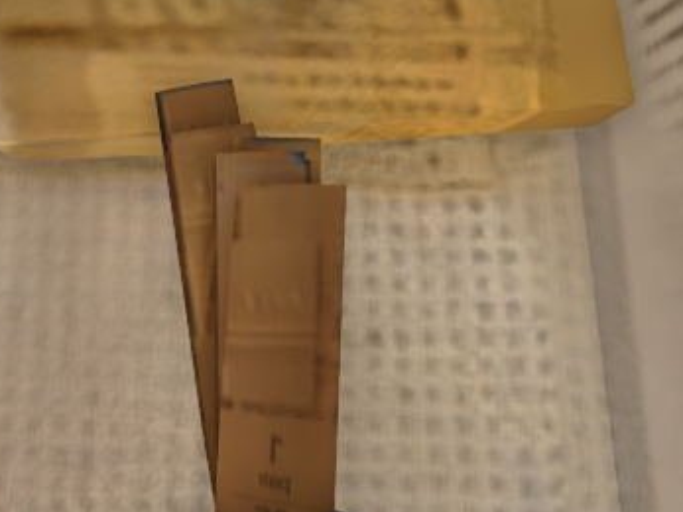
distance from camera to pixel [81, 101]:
16.7 cm
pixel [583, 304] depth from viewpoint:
22.6 cm
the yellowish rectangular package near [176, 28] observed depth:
17.8 cm
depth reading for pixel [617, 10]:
21.3 cm
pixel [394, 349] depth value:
20.8 cm
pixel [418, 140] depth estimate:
22.3 cm
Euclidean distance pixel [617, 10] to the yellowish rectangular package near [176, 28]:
18.5 cm
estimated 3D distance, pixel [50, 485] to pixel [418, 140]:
22.1 cm
